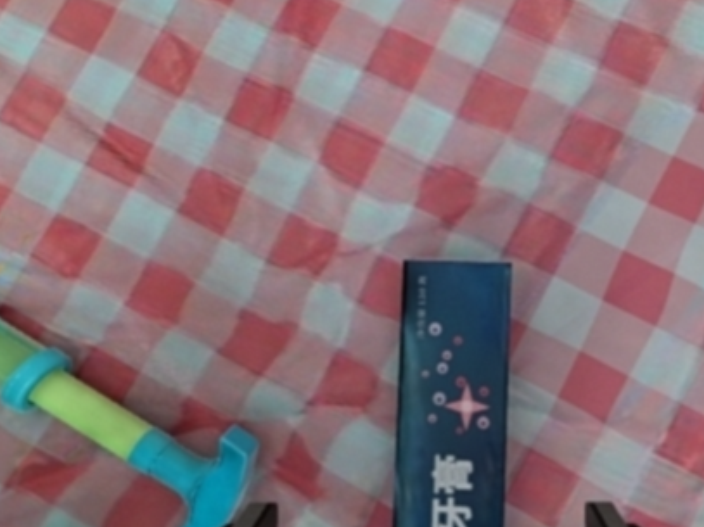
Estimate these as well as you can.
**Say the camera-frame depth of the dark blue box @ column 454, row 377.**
24.3 cm

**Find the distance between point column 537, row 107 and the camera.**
26.0 cm

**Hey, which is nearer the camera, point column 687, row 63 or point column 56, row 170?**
point column 687, row 63

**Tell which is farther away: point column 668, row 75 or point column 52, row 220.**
point column 52, row 220

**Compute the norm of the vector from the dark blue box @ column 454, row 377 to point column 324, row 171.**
13.2 cm

